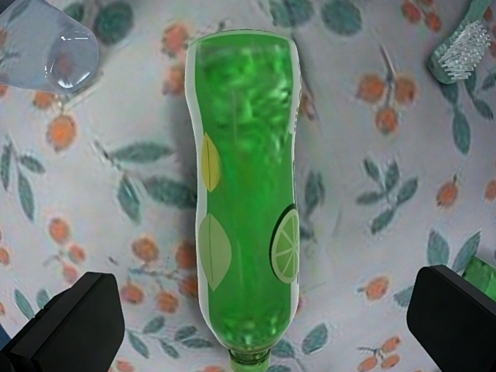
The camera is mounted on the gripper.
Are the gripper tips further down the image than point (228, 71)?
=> Yes.
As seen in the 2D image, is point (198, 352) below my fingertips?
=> Yes.
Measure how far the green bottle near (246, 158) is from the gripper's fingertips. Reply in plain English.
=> The gap between the jaw tips and the green bottle near (246, 158) is about 7.1 centimeters.
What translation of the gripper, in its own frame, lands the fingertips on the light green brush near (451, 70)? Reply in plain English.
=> Reaching the light green brush near (451, 70) means the fingers travel 16.0 centimeters to the right, 10.7 centimeters up and 11.4 centimeters forward.
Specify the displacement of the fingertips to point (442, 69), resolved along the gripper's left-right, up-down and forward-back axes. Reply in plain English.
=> To land the fingertips on point (442, 69), translate the gripper 15.1 centimeters to the right, 10.6 centimeters up and 11.5 centimeters forward.
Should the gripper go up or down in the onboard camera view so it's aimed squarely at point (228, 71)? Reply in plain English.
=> For the jaws to point directly at point (228, 71), the camera frame direction is up.
